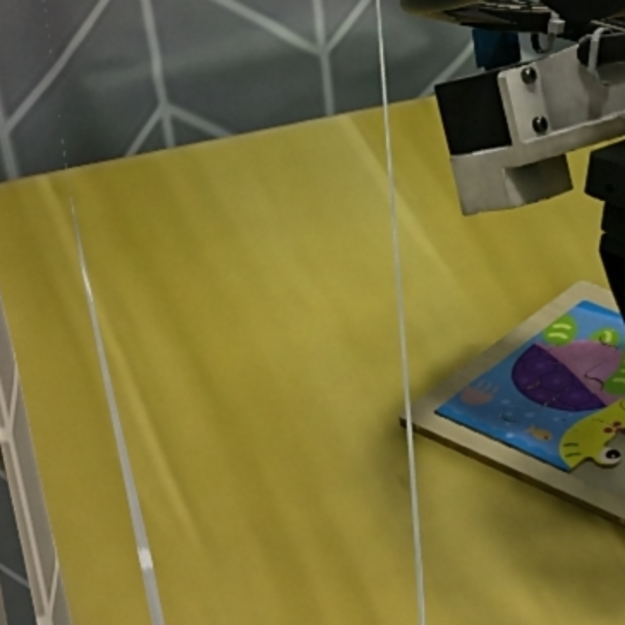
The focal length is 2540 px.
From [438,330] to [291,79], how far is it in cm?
21.2

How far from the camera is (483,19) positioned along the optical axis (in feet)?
2.630

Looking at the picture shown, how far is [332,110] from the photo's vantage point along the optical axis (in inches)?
44.78

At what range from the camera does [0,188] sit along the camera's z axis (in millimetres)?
1060

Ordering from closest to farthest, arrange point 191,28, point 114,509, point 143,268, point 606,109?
point 606,109 → point 114,509 → point 143,268 → point 191,28

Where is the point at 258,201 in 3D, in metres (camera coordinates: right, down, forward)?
(-0.022, -0.045, 1.035)

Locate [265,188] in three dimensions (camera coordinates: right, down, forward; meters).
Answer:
(-0.019, -0.051, 1.044)

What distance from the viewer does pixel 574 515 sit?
850 millimetres

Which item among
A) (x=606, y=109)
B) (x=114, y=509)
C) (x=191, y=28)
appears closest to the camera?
(x=606, y=109)

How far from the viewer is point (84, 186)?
1056 mm

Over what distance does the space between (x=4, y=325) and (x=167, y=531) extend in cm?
18.6

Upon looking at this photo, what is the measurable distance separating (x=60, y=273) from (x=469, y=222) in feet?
0.534

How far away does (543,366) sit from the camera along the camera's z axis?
91.5 centimetres

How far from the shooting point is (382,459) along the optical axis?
0.884 m

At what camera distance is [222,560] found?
844 millimetres

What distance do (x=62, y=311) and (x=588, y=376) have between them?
208mm

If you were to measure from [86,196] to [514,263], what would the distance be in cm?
18.5

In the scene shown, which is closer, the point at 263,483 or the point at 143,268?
the point at 263,483

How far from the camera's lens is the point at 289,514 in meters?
0.862

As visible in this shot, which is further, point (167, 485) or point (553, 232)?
point (553, 232)

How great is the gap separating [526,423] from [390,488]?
0.181 feet

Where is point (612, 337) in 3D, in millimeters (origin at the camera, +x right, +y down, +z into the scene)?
(109, 9, 928)
